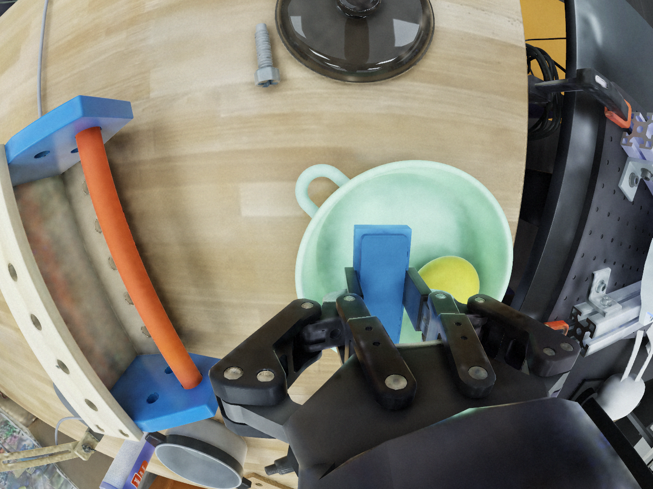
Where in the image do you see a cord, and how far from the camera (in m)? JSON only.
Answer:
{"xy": [40, 96], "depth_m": 0.174}

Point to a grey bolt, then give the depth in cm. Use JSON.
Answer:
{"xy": [268, 73], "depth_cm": 17.4}

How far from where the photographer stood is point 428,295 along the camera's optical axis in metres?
0.132

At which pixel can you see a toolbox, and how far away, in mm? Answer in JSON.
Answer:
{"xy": [79, 284], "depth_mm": 210}

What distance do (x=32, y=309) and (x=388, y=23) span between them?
32.5 cm

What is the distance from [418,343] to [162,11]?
12.05 inches

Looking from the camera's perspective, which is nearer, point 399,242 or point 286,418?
point 286,418

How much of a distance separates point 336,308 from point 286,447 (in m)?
0.337

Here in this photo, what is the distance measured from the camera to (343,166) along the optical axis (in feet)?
0.699

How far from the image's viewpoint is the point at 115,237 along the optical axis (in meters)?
0.162

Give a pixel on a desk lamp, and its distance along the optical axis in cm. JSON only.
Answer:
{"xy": [81, 449], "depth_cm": 28.4}

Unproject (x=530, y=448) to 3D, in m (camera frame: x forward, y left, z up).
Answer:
(0.027, -0.030, -0.030)

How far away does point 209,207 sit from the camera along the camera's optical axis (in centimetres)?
22.5

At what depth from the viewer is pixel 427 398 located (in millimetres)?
70

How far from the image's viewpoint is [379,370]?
75 mm

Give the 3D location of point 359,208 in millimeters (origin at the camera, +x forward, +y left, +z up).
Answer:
(220, -25, 28)

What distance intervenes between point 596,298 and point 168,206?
46.1 centimetres

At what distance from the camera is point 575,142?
7.54 inches

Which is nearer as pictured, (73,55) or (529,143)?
(73,55)

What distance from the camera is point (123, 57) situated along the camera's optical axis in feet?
0.583
